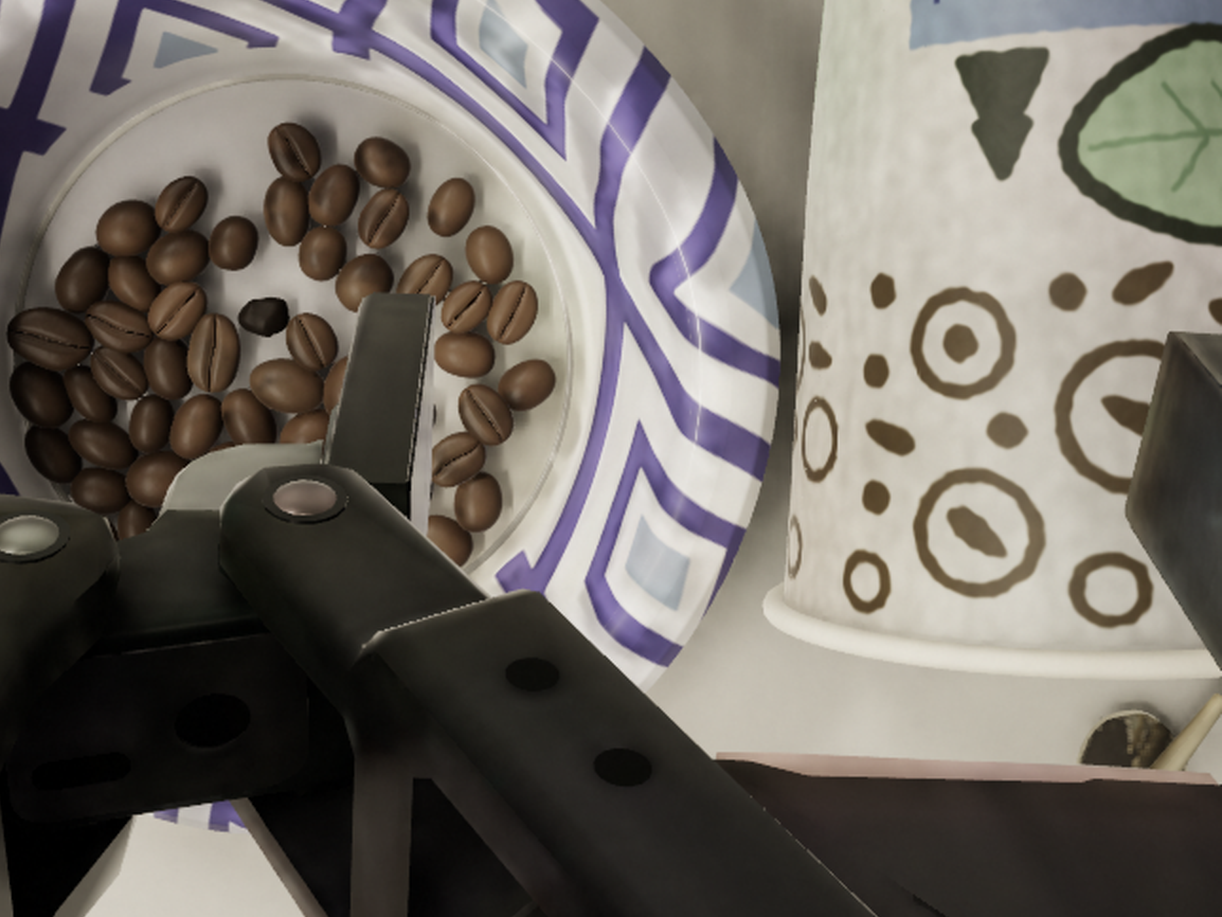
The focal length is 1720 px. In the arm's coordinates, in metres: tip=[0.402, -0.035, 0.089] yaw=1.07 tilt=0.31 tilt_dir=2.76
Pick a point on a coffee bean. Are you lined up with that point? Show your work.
Coffee bean: at (201, 421)
Spot straight below the gripper: (700, 285)
Offset right in the image ≈ -0.079 m
Offset up in the image ≈ -0.030 m
Image right, in the arm's axes = (cos(yaw), sin(yaw)) = (cos(1.07), sin(1.07)) = (0.480, 0.877)
Image up, in the arm's axes = (-sin(yaw), cos(yaw)) = (-0.877, 0.480)
Move = offset right × image right + offset up × image up = -0.079 × (0.480, 0.877) + (-0.030) × (-0.877, 0.480) = (-0.012, -0.084) m
Goal = tip + move = (0.402, -0.035) + (-0.012, -0.084) = (0.390, -0.119) m
Length of the move = √((-0.012)² + (-0.084)²) = 0.085 m
Lined up (within 0.02 m)? 0.085 ≥ 0.02, so no
